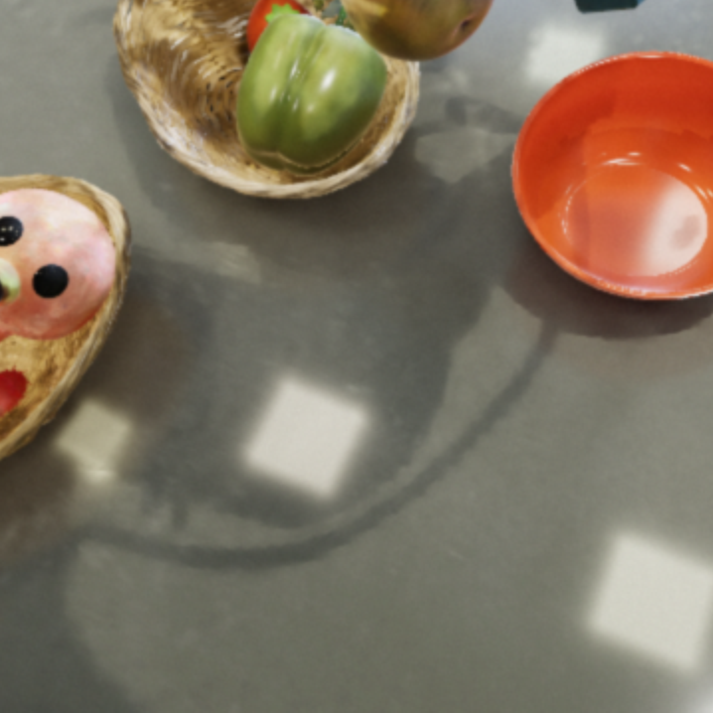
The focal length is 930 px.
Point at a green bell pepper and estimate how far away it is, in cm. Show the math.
Position in the image: (316, 82)
Edge pixels: (271, 168), (343, 23)
Apparent size = sqrt((343 - 271)^2 + (168 - 23)^2) = 162 px
True size: about 9.0 cm
Depth = focal length * true size / apparent size = 930 * 9.0 / 162 = 51.7 cm
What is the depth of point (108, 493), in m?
0.476
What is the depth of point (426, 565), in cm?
43.4
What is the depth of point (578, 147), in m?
0.521
